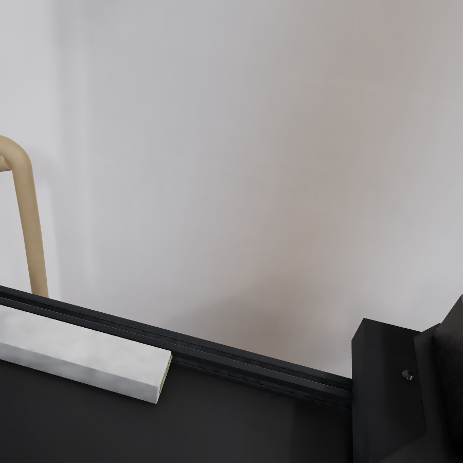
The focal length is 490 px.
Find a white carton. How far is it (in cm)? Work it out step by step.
Pixel: (81, 364)
Edges: (64, 377), (79, 326)
Apparent size = sqrt((79 - 64)**2 + (377 - 326)**2) = 53 px
Actual size ~ 4.1 cm
Distance = focal length * actual size / apparent size = 490 * 4.1 / 53 = 37.9 cm
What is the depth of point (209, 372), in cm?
38.3
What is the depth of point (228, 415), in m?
0.363
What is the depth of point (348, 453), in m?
0.349
